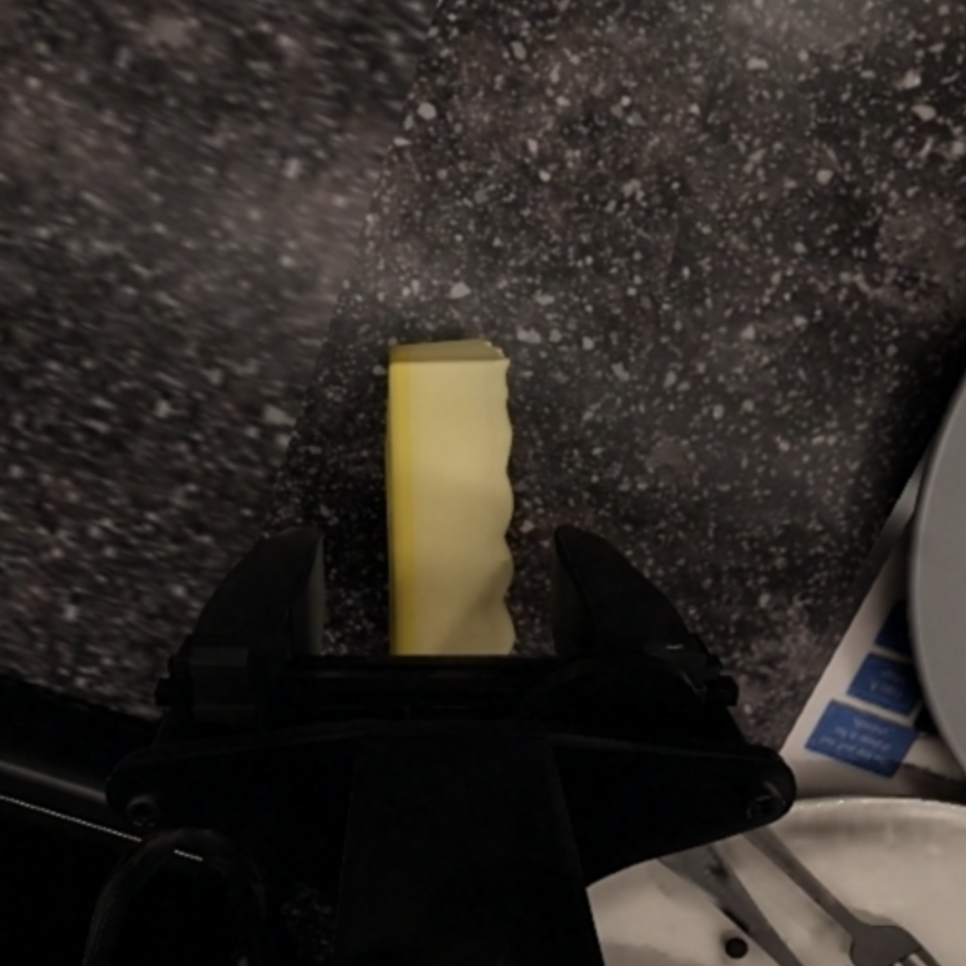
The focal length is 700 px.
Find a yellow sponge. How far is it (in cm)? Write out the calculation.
Pixel: (426, 555)
Edges: (386, 498), (513, 495)
Apparent size = √((513 − 386)² + (498 − 495)²) = 127 px
Real size ≈ 3.1 cm
Distance from the camera = focal length × real size / apparent size = 700 × 3.1 / 127 = 17.1 cm
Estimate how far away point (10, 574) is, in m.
0.23
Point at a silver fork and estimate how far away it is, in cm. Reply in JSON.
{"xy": [866, 941], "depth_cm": 24.6}
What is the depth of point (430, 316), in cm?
21.4
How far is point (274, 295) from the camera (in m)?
0.21
